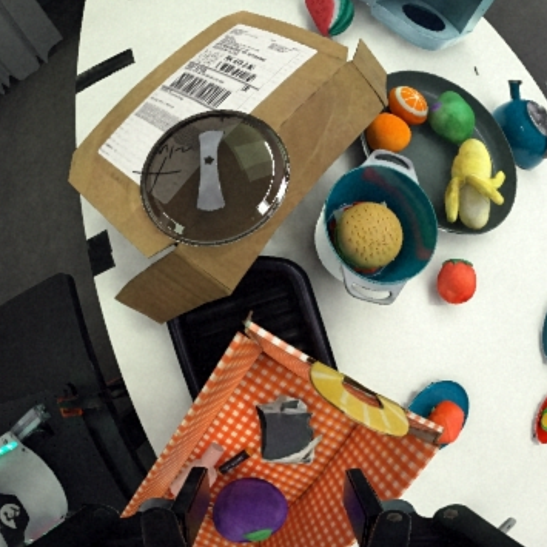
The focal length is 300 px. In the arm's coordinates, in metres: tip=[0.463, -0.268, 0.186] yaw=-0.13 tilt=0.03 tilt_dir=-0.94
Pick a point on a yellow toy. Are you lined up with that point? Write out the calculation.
Yellow toy: pixel (466, 194)
Where the gripper would land: (273, 392)
Gap right in the image ~ 0.230 m
Gap up in the image ~ 0.210 m
Image right, in the arm's axes = (cos(yaw), sin(yaw)) = (cos(-0.13), sin(-0.13)) = (0.992, -0.130)
Image up, in the arm's axes = (-sin(yaw), cos(yaw)) = (0.130, 0.992)
Move = gap right * image right + gap up * image up = 0.230 * (0.992, -0.130) + 0.210 * (0.130, 0.992) = (0.255, 0.178) m
New position = tip + move = (0.463, -0.268) + (0.255, 0.178) = (0.718, -0.090) m
Distance to move = sqrt(0.255**2 + 0.178**2) = 0.311 m
Lined up (within 0.02 m)? 0.311 >= 0.02, so no
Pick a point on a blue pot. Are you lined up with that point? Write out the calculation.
Blue pot: pixel (413, 210)
Where the gripper would land: (273, 392)
Gap right in the image ~ 0.149 m
Gap up in the image ~ 0.182 m
Image right, in the arm's axes = (cos(yaw), sin(yaw)) = (cos(-0.13), sin(-0.13)) = (0.992, -0.130)
Image up, in the arm's axes = (-sin(yaw), cos(yaw)) = (0.130, 0.992)
Move = gap right * image right + gap up * image up = 0.149 * (0.992, -0.130) + 0.182 * (0.130, 0.992) = (0.171, 0.161) m
New position = tip + move = (0.463, -0.268) + (0.171, 0.161) = (0.634, -0.107) m
Distance to move = sqrt(0.171**2 + 0.161**2) = 0.235 m
Lined up (within 0.02 m)? 0.235 >= 0.02, so no
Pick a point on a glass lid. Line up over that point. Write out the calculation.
Glass lid: pixel (245, 184)
Where the gripper would land: (273, 392)
Gap right in the image ~ -0.020 m
Gap up in the image ~ 0.166 m
Image right, in the arm's axes = (cos(yaw), sin(yaw)) = (cos(-0.13), sin(-0.13)) = (0.992, -0.130)
Image up, in the arm's axes = (-sin(yaw), cos(yaw)) = (0.130, 0.992)
Move = gap right * image right + gap up * image up = -0.020 * (0.992, -0.130) + 0.166 * (0.130, 0.992) = (0.002, 0.167) m
New position = tip + move = (0.463, -0.268) + (0.002, 0.167) = (0.465, -0.101) m
Distance to move = sqrt(0.002**2 + 0.167**2) = 0.167 m
Lined up before the move (within 0.02 m)? 0.167 >= 0.02, so no
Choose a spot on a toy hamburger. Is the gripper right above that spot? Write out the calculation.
Toy hamburger: pixel (359, 250)
Where the gripper would land: (273, 392)
Gap right in the image ~ 0.082 m
Gap up in the image ~ 0.136 m
Image right, in the arm's axes = (cos(yaw), sin(yaw)) = (cos(-0.13), sin(-0.13)) = (0.992, -0.130)
Image up, in the arm's axes = (-sin(yaw), cos(yaw)) = (0.130, 0.992)
Move = gap right * image right + gap up * image up = 0.082 * (0.992, -0.130) + 0.136 * (0.130, 0.992) = (0.099, 0.124) m
New position = tip + move = (0.463, -0.268) + (0.099, 0.124) = (0.562, -0.144) m
Distance to move = sqrt(0.099**2 + 0.124**2) = 0.159 m
Lined up (within 0.02 m)? 0.159 >= 0.02, so no
